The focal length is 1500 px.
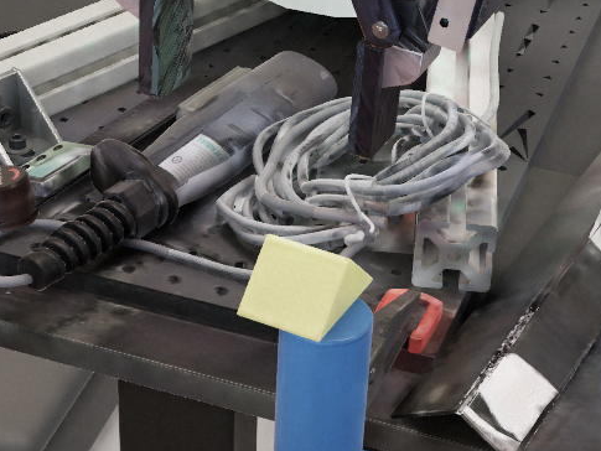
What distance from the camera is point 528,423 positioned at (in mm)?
678

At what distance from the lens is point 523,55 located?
991 millimetres

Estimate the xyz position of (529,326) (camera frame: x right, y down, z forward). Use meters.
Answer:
(0.111, 0.049, 0.721)

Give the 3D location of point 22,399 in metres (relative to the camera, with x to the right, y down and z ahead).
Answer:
(-0.302, 0.190, 1.647)

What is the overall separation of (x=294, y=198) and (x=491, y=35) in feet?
0.726

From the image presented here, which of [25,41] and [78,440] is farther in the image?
[78,440]

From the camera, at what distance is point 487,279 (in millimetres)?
749

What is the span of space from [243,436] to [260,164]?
0.161m

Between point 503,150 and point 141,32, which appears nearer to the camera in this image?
point 141,32

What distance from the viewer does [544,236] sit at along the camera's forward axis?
813 millimetres

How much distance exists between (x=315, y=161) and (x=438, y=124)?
0.082 m

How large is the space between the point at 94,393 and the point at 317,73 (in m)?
0.950

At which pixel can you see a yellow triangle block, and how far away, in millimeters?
(314, 285), 467 millimeters

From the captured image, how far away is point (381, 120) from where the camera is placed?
1.425ft

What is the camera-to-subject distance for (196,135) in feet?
2.665

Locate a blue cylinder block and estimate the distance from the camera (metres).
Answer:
[327,380], 0.471 metres

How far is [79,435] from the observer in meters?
1.740

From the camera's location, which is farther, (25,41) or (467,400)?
(25,41)

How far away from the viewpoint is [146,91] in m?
0.458
